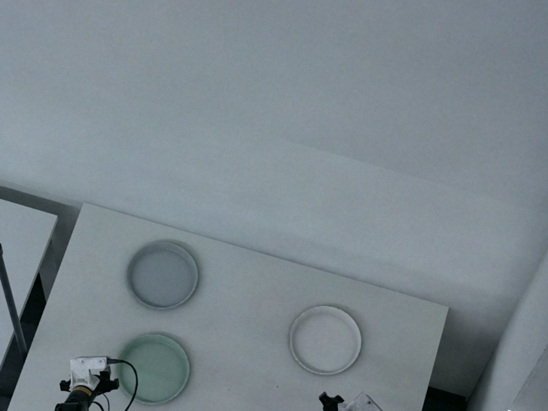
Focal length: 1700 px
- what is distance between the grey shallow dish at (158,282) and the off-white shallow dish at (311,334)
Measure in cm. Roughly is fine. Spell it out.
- Forty-two centimetres.
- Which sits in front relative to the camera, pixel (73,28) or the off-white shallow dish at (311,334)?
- Pixel (73,28).
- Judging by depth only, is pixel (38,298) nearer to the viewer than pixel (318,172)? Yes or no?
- No.
